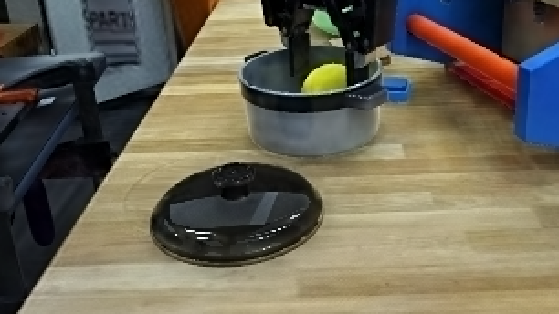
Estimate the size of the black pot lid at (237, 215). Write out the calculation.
Actual size ≈ 12.1 cm
Endpoints: (151, 215), (325, 215)
Size in pixels = 325 − 151 = 174 px
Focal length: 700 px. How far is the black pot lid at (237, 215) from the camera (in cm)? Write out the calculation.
Depth = focal length × actual size / size in pixels = 700 × 12.1 / 174 = 48.7 cm
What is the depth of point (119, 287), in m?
0.43
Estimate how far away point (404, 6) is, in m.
0.70
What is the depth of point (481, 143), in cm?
58.8
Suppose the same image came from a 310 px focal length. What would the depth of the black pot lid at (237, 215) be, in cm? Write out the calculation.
Depth = focal length × actual size / size in pixels = 310 × 12.1 / 174 = 21.6 cm
